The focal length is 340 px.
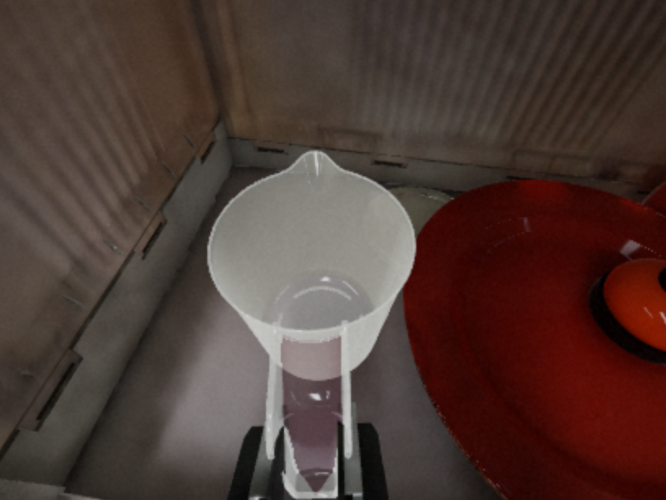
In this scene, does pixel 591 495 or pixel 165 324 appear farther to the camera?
pixel 165 324

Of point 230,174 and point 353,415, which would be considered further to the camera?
point 230,174

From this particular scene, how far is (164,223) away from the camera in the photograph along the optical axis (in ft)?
0.815

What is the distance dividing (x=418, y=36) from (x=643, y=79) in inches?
6.56

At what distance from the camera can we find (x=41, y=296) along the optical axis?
16.8 cm

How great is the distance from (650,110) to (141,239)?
0.385 m

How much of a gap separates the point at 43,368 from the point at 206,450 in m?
0.094

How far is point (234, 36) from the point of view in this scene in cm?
25.5

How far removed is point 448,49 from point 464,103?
0.047 m

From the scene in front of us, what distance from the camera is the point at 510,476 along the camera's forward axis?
17.7cm

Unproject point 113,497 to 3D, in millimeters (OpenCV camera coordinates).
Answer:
(-115, 128, 193)

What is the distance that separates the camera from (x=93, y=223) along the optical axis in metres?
0.191

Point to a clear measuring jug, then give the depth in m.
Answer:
(304,250), 0.205 m

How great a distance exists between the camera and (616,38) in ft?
0.723

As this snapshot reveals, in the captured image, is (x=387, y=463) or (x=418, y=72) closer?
(x=387, y=463)

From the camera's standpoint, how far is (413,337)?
214 millimetres

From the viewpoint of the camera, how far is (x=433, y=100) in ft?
0.896

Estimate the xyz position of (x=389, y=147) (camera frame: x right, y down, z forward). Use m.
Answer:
(0.052, -0.098, 0.312)
